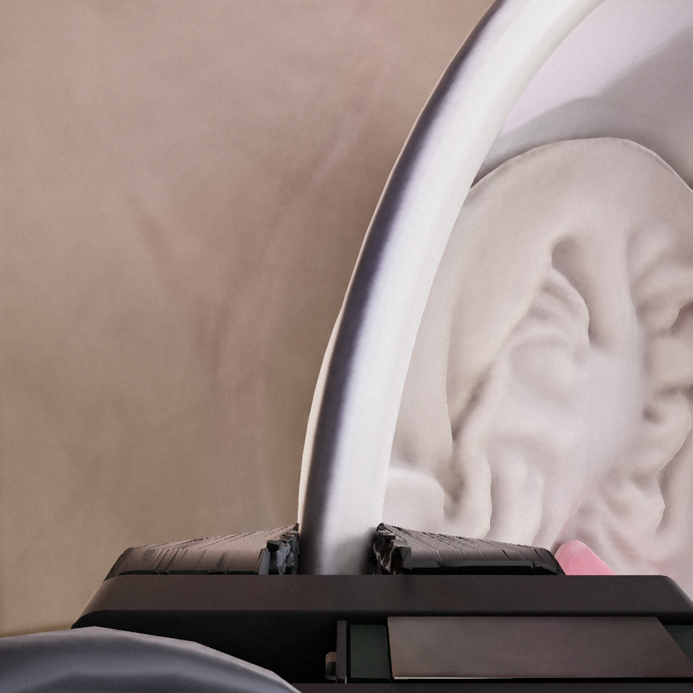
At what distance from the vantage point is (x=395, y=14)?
286 mm

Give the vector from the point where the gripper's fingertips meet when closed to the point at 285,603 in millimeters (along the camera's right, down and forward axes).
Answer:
(-6, -18, -87)

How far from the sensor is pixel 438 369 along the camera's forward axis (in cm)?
23.8

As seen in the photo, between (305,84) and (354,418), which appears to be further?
(305,84)

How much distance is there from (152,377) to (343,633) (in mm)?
180

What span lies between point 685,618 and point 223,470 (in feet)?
0.64

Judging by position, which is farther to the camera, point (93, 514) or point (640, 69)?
point (640, 69)

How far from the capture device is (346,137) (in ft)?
0.91

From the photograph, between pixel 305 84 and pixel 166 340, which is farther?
pixel 305 84

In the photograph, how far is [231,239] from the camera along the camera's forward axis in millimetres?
255

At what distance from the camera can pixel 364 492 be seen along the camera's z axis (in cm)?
12.5

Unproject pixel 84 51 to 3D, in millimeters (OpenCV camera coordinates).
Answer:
(-82, -93, 230)

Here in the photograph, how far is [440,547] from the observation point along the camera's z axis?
0.313ft

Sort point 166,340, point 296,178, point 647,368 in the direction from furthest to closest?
point 647,368, point 296,178, point 166,340

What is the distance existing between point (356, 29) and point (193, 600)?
0.810 feet

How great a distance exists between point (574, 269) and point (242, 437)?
143 millimetres

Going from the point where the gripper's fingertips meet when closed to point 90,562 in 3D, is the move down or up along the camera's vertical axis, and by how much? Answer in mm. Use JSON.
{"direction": "down", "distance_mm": 23}

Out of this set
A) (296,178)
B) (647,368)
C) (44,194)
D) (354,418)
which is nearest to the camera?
(354,418)

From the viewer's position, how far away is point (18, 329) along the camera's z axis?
222 millimetres

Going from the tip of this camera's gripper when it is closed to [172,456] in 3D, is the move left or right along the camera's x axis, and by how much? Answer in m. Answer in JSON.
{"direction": "left", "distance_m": 0.058}

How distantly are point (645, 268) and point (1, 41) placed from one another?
0.815 feet

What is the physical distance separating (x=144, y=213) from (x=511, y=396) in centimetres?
14.2

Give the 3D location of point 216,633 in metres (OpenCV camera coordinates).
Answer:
(-0.014, 0.031, 0.080)

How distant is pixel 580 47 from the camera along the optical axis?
0.21 m

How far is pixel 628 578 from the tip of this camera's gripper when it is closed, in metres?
0.09

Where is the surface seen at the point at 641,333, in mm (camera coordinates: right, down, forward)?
(125, -5, 309)

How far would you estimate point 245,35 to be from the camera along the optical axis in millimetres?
256
